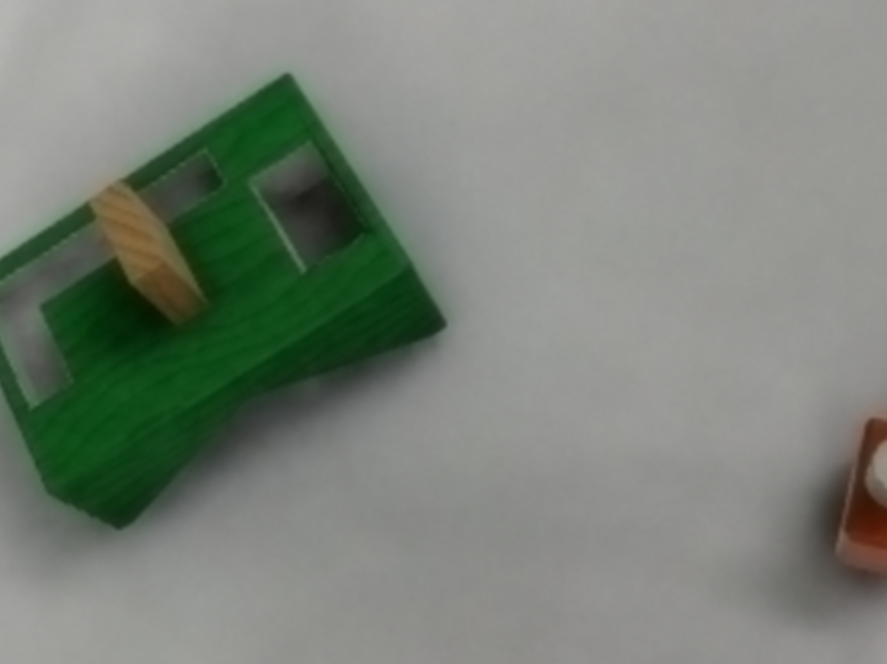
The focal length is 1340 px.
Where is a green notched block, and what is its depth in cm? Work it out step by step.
Position in the image: (311, 253)
Endpoints: (16, 424), (369, 197)
Apparent span = sqrt((369 - 16)^2 + (424 - 197)^2) = 420 px
Physical span ≈ 8.8 cm
Depth = focal length * physical span / apparent span = 1340 * 8.8 / 420 = 28.1 cm
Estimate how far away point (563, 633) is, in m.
0.268
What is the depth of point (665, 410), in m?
0.277
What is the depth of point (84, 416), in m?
0.277
